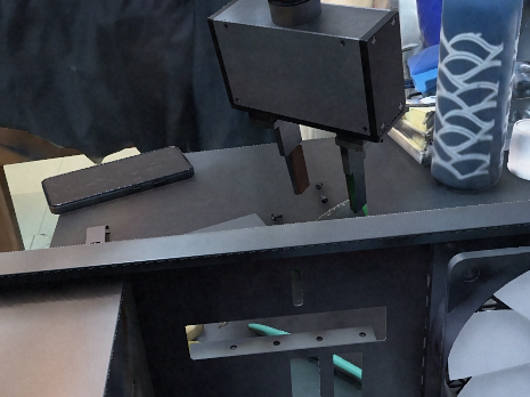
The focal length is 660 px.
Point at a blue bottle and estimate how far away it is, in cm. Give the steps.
Pixel: (481, 11)
Edges: (437, 70), (513, 76)
Size in the image = √((513 - 437)² + (76 - 70)²) = 76 px
Real size ≈ 7.1 cm
Depth = focal length · real size / size in the image = 660 · 7.1 / 76 = 61.7 cm
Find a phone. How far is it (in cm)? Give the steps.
Pixel: (122, 181)
Edges: (45, 198), (188, 159)
Size in the image = √((188 - 45)² + (198 - 159)²) = 148 px
Real size ≈ 16.8 cm
Depth = focal length · real size / size in the image = 660 · 16.8 / 148 = 74.9 cm
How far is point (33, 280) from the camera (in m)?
0.263
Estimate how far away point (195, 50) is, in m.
1.133
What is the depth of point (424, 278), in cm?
29.2
